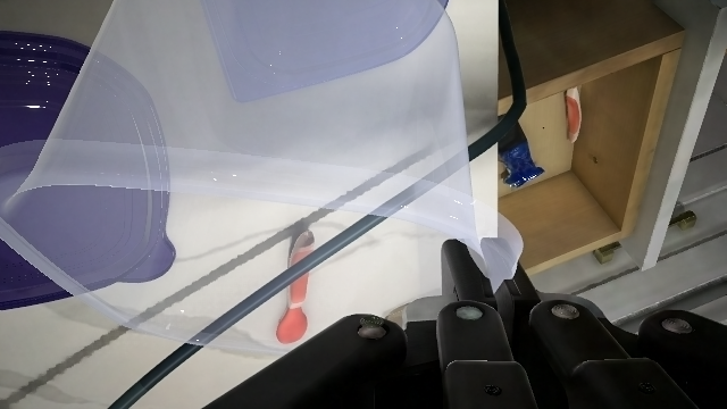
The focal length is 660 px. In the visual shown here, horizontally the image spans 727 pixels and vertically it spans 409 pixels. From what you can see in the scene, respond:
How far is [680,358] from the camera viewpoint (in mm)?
110

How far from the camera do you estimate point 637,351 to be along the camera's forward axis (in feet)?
0.386

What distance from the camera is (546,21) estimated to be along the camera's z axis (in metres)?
0.579

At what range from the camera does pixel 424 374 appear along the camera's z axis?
0.373ft

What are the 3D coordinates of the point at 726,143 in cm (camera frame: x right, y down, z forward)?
(56.0, -9.4, 101.1)

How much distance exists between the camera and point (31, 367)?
1.396 feet

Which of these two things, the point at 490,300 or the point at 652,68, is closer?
the point at 490,300

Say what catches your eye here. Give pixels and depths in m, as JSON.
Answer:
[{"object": "slim red utensil", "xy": [571, 96], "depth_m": 0.698}]

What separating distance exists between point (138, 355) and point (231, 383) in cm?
9.4

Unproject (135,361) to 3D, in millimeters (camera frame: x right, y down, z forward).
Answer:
(-160, 110, 460)

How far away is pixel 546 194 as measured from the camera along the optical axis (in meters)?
0.800

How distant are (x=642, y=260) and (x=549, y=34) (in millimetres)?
336

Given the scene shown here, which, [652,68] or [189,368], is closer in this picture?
[189,368]

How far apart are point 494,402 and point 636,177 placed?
25.61 inches

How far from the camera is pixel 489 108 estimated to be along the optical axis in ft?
1.303

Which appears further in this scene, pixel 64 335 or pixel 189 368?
pixel 189 368

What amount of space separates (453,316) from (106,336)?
14.45 inches

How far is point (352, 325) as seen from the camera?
0.117 m
